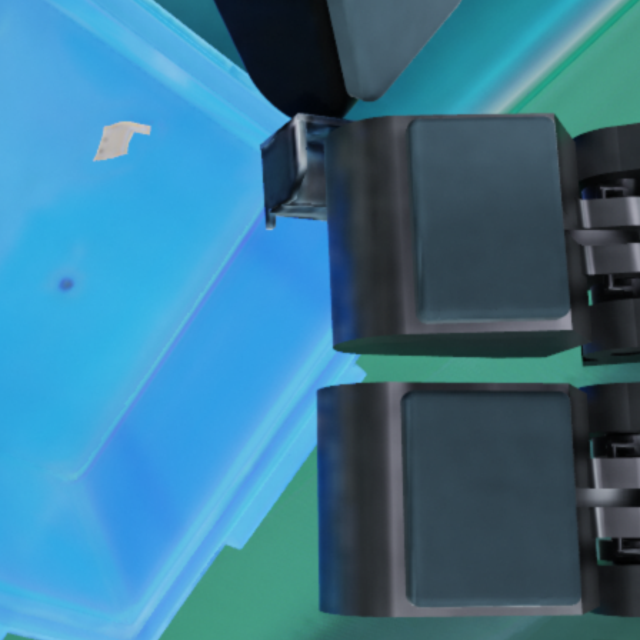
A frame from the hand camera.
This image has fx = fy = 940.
Input: Give the depth of the surface at column 636, row 372 relative to the camera.
a: 14.9 in
b: 32.2 in
Output: a
Input: The surface at column 47, row 12 closer than 5 in to the lens?
a: No
b: Yes
Output: a
Input: please estimate depth for the surface at column 626, row 165
a: 0.4 in
b: 2.1 in
c: 4.4 in
d: 1.0 in
Output: c
Input: Depth comparison between the surface at column 452, row 397 and the surface at column 315, row 585: which is farther?
a: the surface at column 315, row 585
b: the surface at column 452, row 397
Output: a
Input: Find the real distance, not the image one, between the surface at column 315, row 585 and the surface at column 623, row 570.
a: 9.9 in
b: 16.1 in
Output: a
